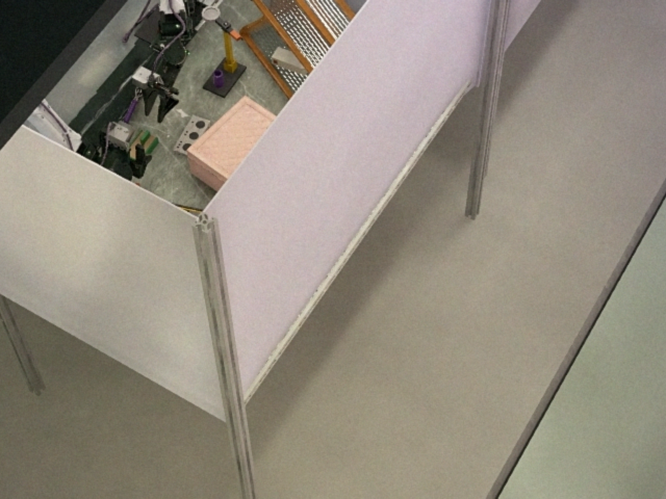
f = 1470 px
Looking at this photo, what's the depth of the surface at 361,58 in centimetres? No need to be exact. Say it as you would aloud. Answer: three hundred fifteen centimetres
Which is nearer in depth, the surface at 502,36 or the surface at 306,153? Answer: the surface at 306,153
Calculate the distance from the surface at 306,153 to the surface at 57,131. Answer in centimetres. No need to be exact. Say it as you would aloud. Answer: seventy-seven centimetres
